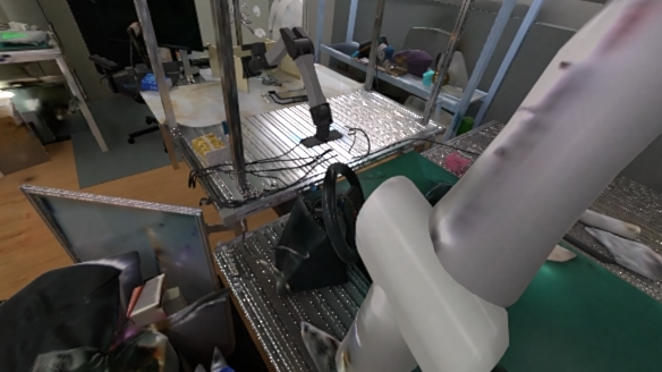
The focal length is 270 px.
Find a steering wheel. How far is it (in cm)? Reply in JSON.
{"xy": [320, 270], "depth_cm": 68.8}
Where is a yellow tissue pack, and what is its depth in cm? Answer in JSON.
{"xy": [221, 154], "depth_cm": 100.4}
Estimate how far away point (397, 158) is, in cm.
122.3
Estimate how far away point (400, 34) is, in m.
2.691
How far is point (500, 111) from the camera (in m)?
2.135
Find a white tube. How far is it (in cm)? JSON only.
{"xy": [587, 217], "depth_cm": 97.9}
